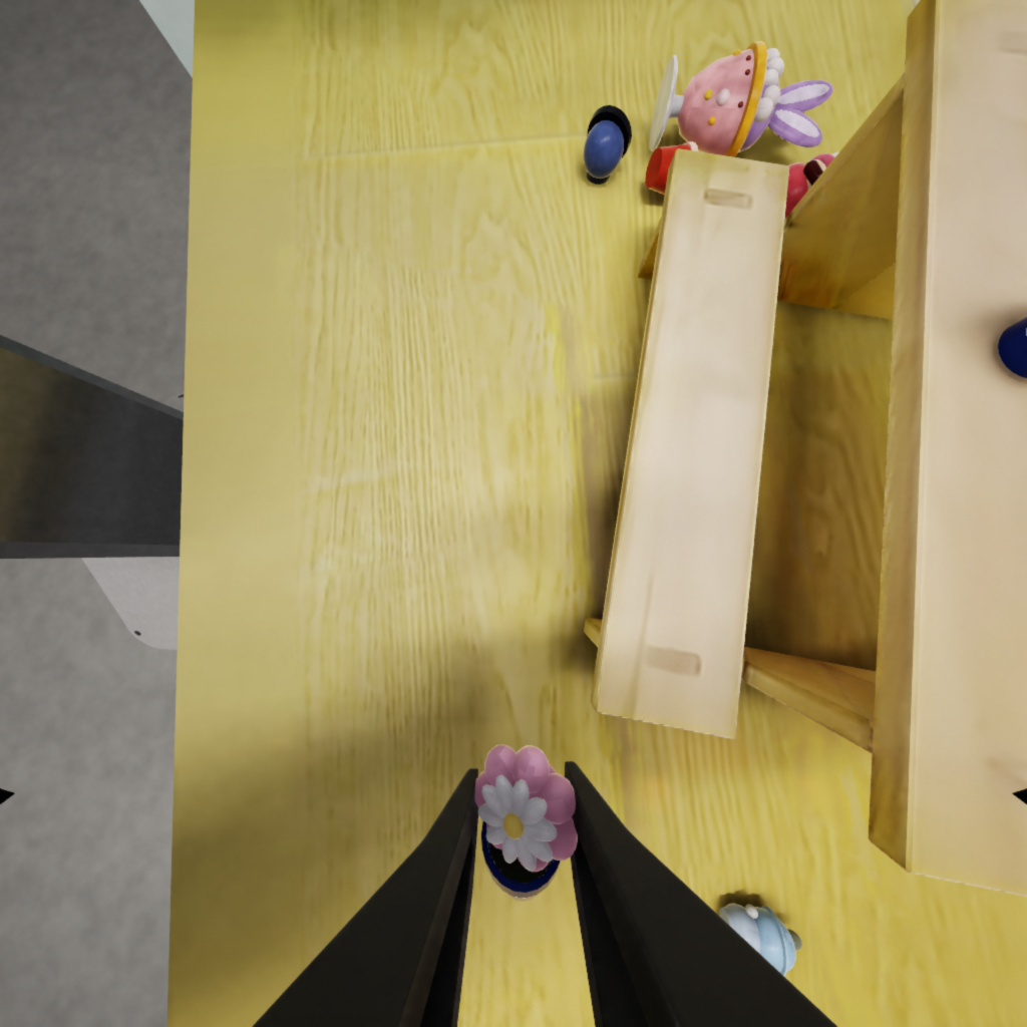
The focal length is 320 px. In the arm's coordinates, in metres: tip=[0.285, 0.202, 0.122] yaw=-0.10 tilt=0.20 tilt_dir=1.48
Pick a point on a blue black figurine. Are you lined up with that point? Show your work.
Blue black figurine: at (610, 118)
Where the gripper would land: (517, 675)
Offset right in the image ≈ 0.056 m
Offset up in the image ≈ 0.340 m
Image right, in the arm's axes = (cos(yaw), sin(yaw)) = (cos(-0.10), sin(-0.10)) = (0.995, -0.100)
Image up, in the arm's axes = (-sin(yaw), cos(yaw)) = (0.100, 0.995)
Move = offset right · image right + offset up · image up = 0.056 · (0.995, -0.100) + 0.340 · (0.100, 0.995) = (0.090, 0.333) m
New position = tip + move = (0.285, 0.202) + (0.090, 0.333) = (0.375, 0.535) m
Distance to move = √(0.090² + 0.333²) = 0.345 m
Lined up (within 0.02 m)? 0.345 ≥ 0.02, so no
